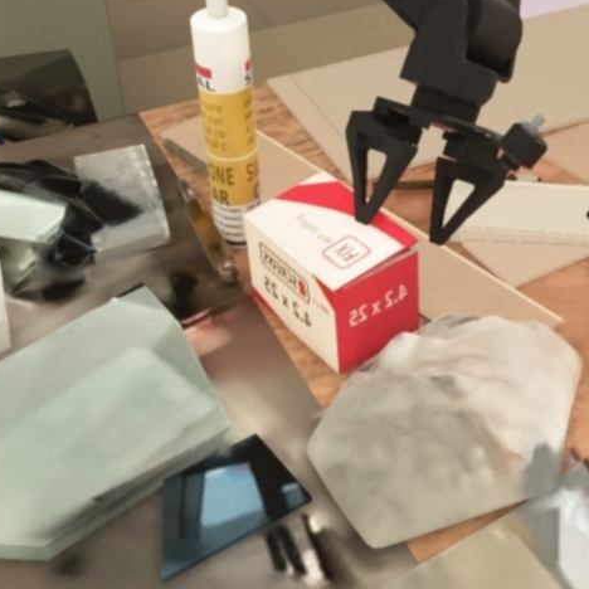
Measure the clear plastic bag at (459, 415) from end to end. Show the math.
Real size ≈ 22.2 cm
Opposite edges: (313, 465), (579, 375)
Size in the image = sqrt((579 - 313)^2 + (465 - 375)^2) = 281 px
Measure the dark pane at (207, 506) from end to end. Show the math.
Real size ≈ 10.3 cm
Opposite edges: (162, 532), (284, 464)
Size in the image = sqrt((284 - 162)^2 + (532 - 464)^2) = 140 px
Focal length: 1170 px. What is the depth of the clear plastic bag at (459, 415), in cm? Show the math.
Depth = focal length * real size / size in the image = 1170 * 22.2 / 281 = 92.4 cm
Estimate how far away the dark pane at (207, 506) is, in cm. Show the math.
Depth = focal length * real size / size in the image = 1170 * 10.3 / 140 = 86.1 cm
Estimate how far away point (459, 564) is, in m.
0.79
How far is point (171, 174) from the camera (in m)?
1.20
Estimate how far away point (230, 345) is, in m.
0.98
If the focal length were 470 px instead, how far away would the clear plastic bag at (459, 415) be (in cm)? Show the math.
Depth = focal length * real size / size in the image = 470 * 22.2 / 281 = 37.1 cm
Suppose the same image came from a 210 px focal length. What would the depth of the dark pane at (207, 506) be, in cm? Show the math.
Depth = focal length * real size / size in the image = 210 * 10.3 / 140 = 15.4 cm
